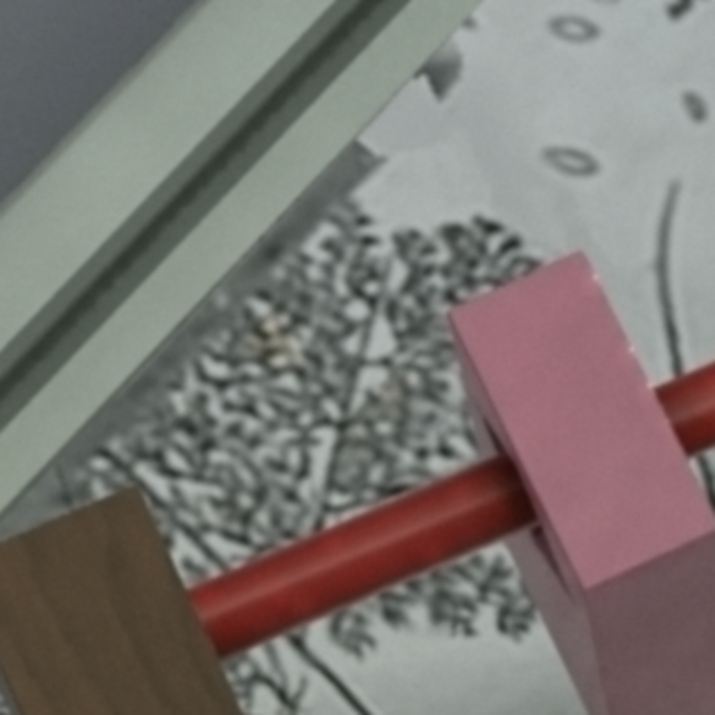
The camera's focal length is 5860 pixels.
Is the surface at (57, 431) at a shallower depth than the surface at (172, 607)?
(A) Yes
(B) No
B
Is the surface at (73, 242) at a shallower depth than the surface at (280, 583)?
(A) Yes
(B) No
B
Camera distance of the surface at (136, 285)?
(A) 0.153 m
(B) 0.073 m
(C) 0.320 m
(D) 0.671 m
D
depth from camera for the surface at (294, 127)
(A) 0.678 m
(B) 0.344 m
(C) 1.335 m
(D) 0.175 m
A
